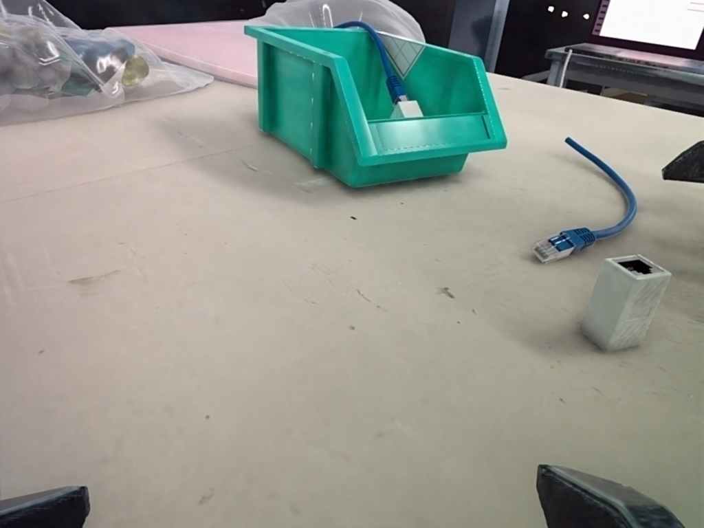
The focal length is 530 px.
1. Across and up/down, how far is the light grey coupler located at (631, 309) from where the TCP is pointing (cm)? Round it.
Shift it 12 cm right and 1 cm up.
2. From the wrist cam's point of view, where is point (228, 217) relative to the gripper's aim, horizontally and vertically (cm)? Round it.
I'd say 6 cm left and 3 cm up.
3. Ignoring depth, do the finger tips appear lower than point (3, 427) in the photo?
Yes.
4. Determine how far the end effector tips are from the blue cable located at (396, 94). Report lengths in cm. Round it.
The blue cable located at (396, 94) is 37 cm away.
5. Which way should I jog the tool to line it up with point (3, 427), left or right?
Left.
